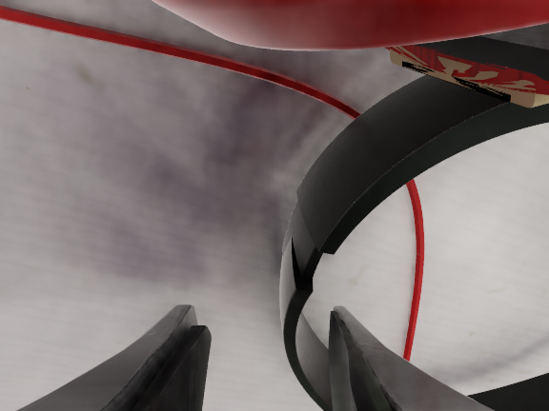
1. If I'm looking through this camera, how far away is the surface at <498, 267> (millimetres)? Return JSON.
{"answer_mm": 183}
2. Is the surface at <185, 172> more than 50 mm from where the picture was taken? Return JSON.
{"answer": true}
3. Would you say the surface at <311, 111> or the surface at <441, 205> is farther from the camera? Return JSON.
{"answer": "surface at <441, 205>"}
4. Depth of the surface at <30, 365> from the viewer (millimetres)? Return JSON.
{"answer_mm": 161}
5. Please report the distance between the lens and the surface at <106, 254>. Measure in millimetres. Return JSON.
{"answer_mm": 143}
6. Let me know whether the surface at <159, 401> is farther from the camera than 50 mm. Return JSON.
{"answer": true}
